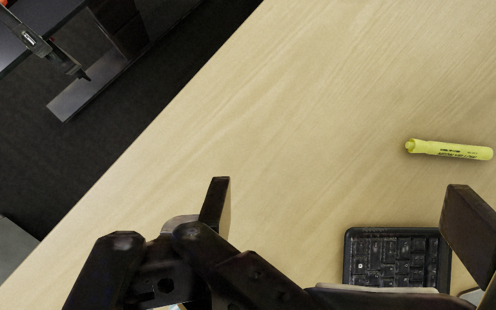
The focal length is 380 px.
[request] How far must you still advance to be level with the yellow highlighter at (x=460, y=148)?
[reply] The yellow highlighter at (x=460, y=148): 322 mm.
[request] am i left of the yellow highlighter at (x=460, y=148)
[reply] Yes.
[request] Give the depth of the spot at pixel (x=327, y=68) relative to the camera.
[reply] 476 mm, roughly.
[request] Work out whether, in its camera frame, the gripper shifts up or down to point straight at the spot at pixel (x=316, y=16).
[reply] Up.
